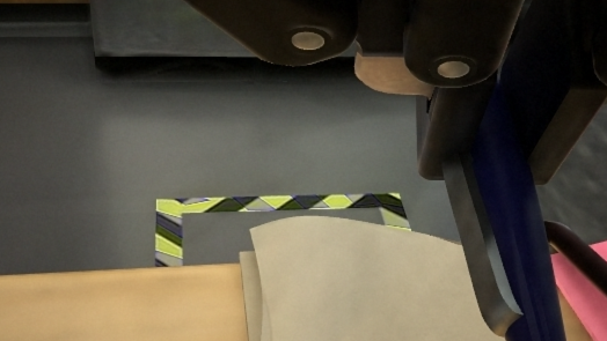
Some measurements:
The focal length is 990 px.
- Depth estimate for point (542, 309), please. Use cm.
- Point (542, 309) appears at a camera distance of 12.6 cm.
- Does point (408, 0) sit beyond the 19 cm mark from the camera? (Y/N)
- N
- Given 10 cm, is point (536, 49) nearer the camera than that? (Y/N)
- N
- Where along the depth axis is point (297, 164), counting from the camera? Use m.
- Looking through the camera, point (297, 164) is about 2.085 m away.
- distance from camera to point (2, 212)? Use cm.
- Point (2, 212) has a depth from the camera of 190.6 cm.
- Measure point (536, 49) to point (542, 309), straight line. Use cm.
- The Euclidean distance from point (536, 49) to point (542, 309) measures 4.2 cm.
